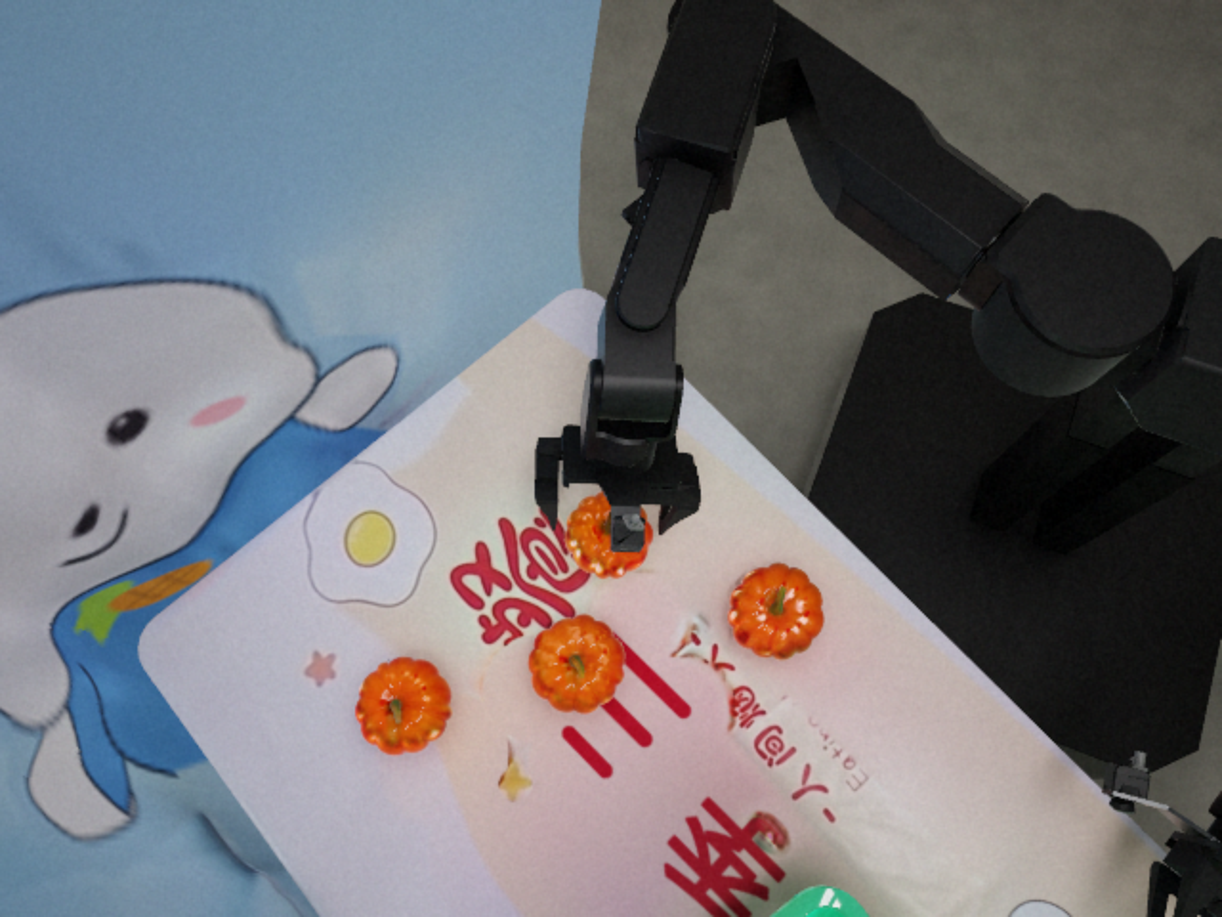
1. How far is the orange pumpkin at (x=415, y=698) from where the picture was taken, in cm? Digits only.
85.4
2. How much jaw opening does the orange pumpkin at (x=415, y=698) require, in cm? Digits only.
8.5
